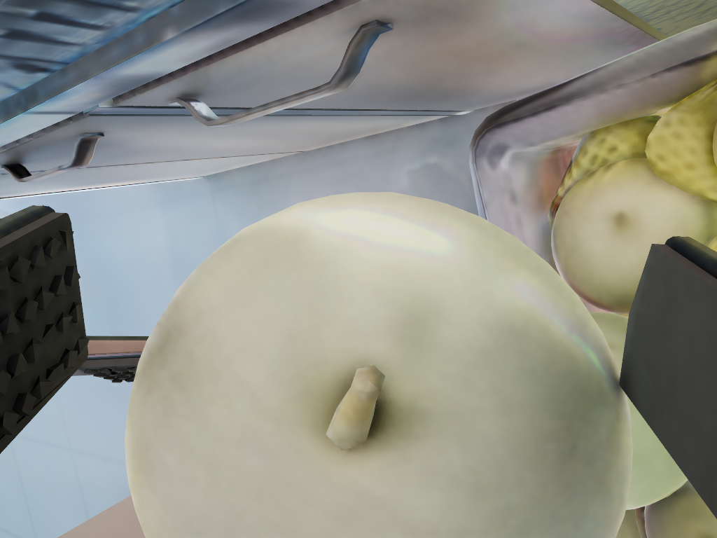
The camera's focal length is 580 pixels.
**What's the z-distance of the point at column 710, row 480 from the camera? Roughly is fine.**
I'd say 7cm.

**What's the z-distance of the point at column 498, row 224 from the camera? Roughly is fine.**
I'd say 35cm.

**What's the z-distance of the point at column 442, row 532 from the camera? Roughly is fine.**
I'd say 7cm.

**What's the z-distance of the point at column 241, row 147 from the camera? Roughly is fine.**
I'd say 103cm.

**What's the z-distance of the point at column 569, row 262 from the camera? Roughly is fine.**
I'd say 34cm.

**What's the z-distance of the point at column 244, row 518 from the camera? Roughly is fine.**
I'd say 8cm.

